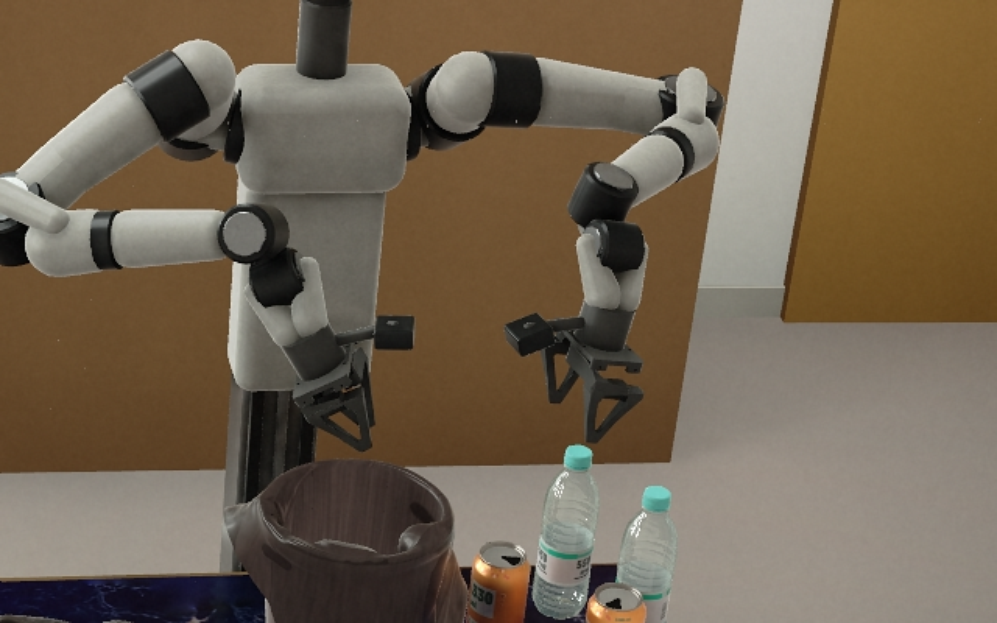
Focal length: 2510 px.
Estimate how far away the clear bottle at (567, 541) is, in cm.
283.5
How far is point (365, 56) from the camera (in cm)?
427.9
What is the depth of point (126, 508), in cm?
446.8
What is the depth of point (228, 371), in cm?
451.9
